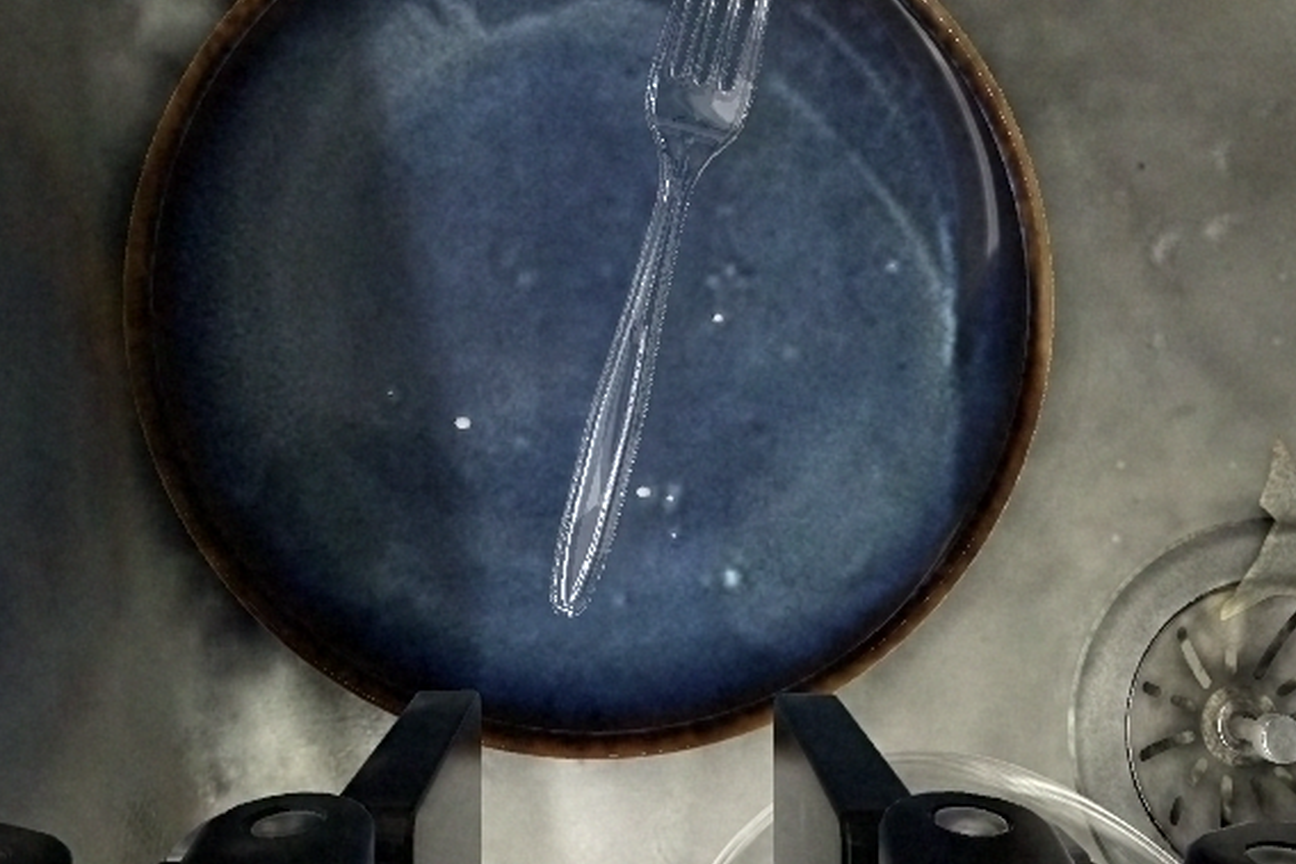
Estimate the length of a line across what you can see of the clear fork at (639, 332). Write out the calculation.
Physical size ~ 13.8 cm
Edges: (568, 617), (702, 82)
Size in pixels = sqrt((702 - 568)**2 + (617 - 82)**2) = 552 px
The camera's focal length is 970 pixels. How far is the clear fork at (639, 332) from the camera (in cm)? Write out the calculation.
Distance = focal length * physical size / size in pixels = 970 * 13.8 / 552 = 24.2 cm
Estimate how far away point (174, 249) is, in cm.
22.7
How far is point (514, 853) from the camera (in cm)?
23.9
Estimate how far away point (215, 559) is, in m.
0.21
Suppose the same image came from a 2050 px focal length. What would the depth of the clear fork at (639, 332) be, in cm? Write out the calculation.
Distance = focal length * physical size / size in pixels = 2050 * 13.8 / 552 = 51.2 cm
